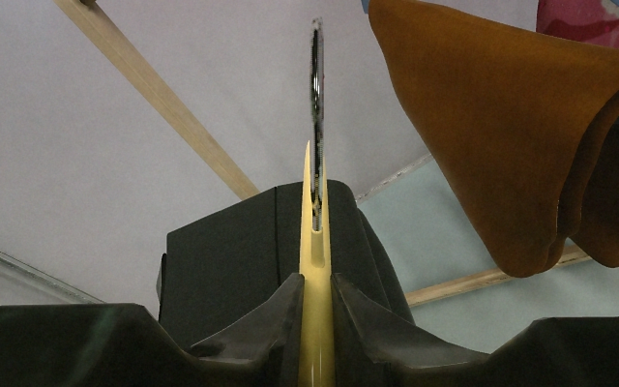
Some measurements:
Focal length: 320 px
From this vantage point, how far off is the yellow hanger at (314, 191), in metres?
0.076m

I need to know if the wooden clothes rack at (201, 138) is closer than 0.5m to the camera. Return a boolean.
true

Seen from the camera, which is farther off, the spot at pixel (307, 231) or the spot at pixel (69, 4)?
the spot at pixel (69, 4)

